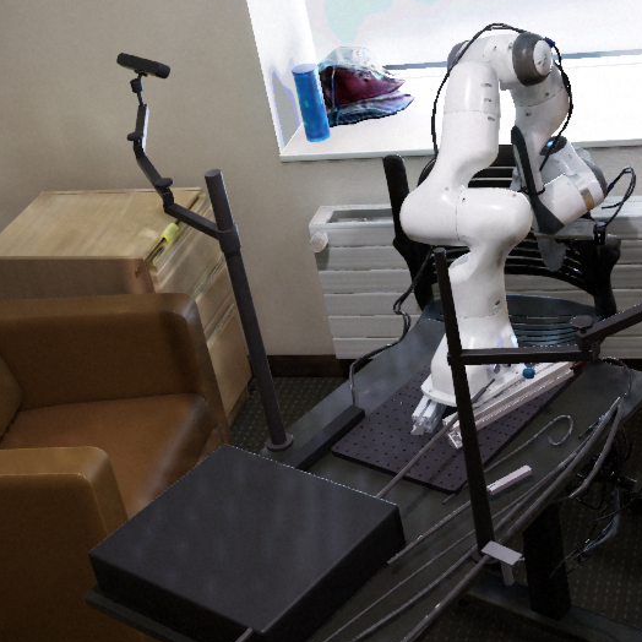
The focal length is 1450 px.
Q: Depth to the blue cylindrical container @ (315, 112), please. Answer in metres.
A: Around 4.08 m.
Q: How far away does the surface at (233, 253) sit from the point where this was shot? Answer in metres.
A: Maybe 2.68 m.
Q: does the surface at (298, 641) sit further than 6 m away from the lens
A: no
